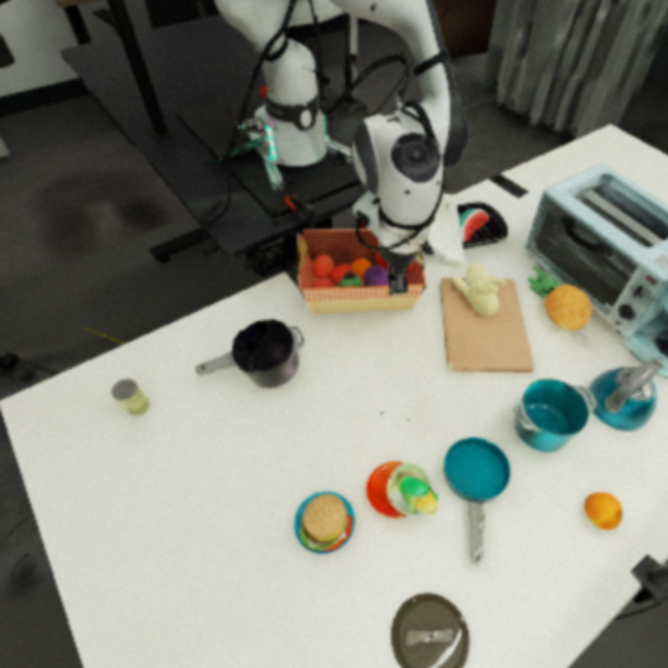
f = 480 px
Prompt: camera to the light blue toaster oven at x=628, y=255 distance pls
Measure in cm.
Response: 85.6

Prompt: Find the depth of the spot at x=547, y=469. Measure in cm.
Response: 80.8

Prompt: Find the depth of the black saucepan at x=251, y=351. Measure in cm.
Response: 97.7

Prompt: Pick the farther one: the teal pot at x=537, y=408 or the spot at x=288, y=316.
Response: spot at x=288, y=316

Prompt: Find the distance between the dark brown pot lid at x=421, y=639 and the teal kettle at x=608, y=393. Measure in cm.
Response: 53.3

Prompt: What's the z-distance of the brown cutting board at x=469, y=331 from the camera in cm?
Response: 98.8

